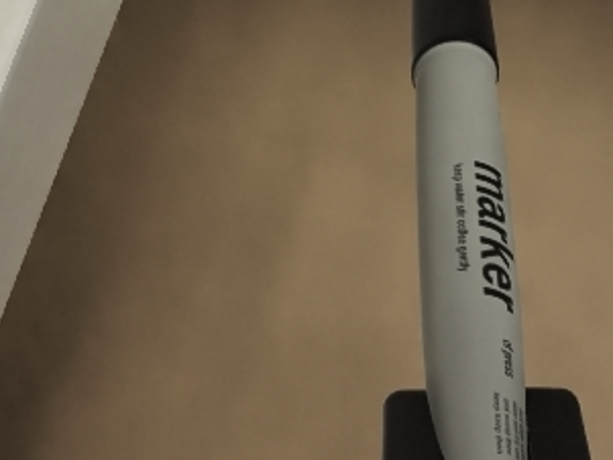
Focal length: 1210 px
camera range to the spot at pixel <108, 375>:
35.9cm.
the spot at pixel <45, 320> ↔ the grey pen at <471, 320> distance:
25.3cm.
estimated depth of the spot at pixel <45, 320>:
36.4cm.
